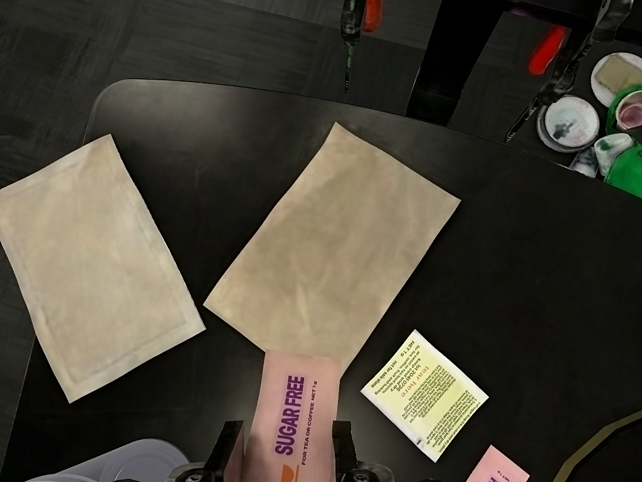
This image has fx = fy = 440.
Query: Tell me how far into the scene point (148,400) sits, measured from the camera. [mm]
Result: 303 mm.
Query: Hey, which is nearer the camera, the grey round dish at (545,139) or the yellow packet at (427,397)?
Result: The yellow packet.
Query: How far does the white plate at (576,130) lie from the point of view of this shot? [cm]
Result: 131.9 cm.
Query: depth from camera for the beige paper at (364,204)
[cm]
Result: 31.5 cm.
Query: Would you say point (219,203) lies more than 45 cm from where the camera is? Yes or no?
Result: No.
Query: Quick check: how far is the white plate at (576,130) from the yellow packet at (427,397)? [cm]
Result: 131.5 cm.
